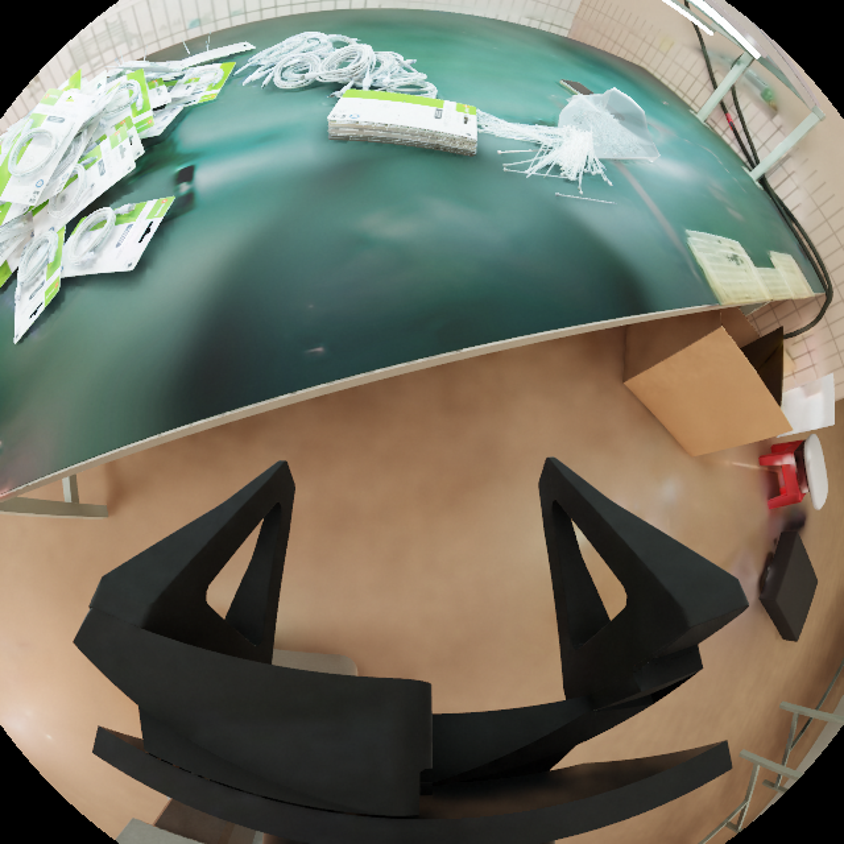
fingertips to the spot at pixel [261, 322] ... 21.4 cm
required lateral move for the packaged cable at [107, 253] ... left
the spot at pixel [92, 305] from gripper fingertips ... 37.8 cm
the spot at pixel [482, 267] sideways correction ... 5.8 cm to the right
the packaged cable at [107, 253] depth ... 24.1 cm
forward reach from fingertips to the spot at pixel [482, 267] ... 24.3 cm
